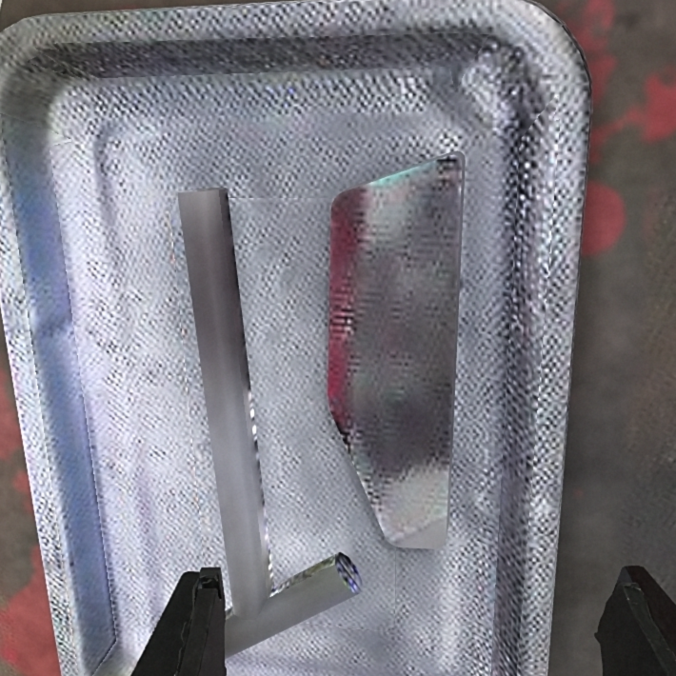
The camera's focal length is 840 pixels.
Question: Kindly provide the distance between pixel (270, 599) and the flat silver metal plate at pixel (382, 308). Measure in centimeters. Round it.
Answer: 13 cm.

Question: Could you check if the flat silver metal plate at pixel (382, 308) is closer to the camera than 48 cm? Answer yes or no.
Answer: Yes.

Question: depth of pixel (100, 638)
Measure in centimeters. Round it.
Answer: 35 cm.

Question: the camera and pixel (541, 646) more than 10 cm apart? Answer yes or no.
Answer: Yes.

